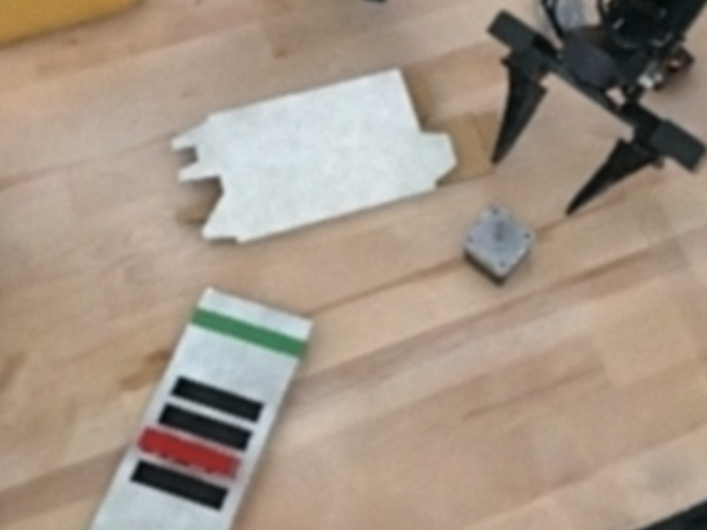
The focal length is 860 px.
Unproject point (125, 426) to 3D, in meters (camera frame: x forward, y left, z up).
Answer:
(0.657, 0.156, -0.111)

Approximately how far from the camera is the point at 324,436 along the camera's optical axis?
25.19 inches

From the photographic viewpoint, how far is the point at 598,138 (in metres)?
0.707

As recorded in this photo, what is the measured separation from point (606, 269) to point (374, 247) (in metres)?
0.185

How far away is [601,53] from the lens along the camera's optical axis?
1.683 feet

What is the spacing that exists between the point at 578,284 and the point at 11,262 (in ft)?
1.445

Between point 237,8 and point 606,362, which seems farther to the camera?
point 237,8

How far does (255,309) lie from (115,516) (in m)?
0.161

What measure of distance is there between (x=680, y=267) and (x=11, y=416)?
50.9 centimetres

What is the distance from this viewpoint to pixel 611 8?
1.828 ft

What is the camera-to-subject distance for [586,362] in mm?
640

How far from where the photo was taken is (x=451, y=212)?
0.694 m

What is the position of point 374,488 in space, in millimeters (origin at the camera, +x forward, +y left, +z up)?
(623, -19, -153)

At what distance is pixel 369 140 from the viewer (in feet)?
2.281

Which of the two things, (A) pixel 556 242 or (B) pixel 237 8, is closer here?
(A) pixel 556 242

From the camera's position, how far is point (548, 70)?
0.603 metres
